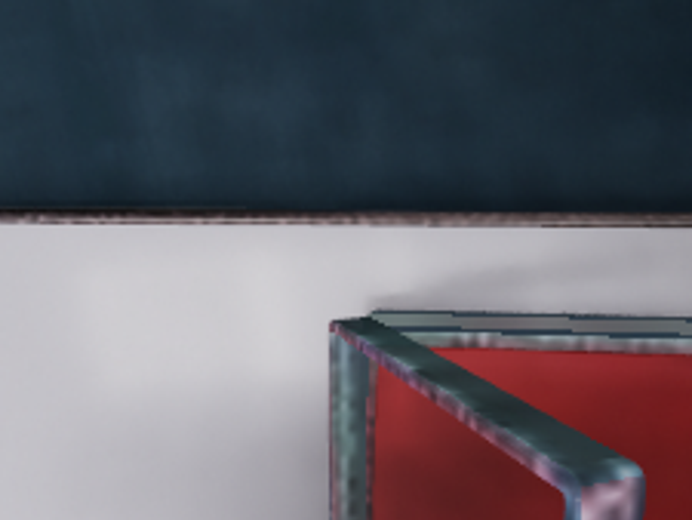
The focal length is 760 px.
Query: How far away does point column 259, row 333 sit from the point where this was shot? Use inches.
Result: 6.2in
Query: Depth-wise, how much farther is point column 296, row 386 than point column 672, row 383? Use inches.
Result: 1.1in
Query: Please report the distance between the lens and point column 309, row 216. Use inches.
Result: 5.9in
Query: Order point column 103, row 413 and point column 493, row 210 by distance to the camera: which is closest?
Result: Point column 493, row 210
